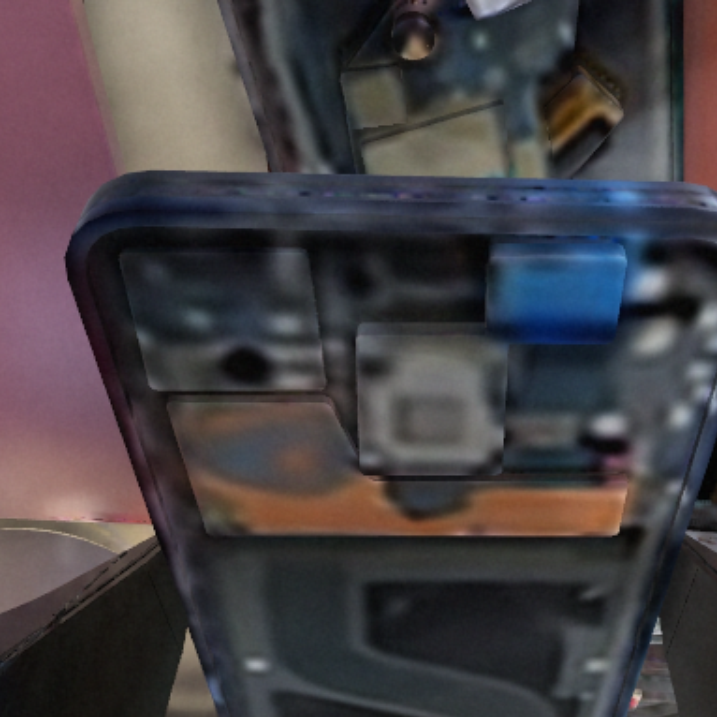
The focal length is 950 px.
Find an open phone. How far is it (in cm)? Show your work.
Position in the image: (571, 369)
Edges: (125, 444), (713, 444)
Apparent size = 713 − 125 = 588 px
Real size ≈ 7.4 cm
Depth = focal length × real size / apparent size = 950 × 7.4 / 588 = 12.0 cm
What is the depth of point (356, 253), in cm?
9.9
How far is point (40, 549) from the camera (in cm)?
27.0
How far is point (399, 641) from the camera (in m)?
0.155
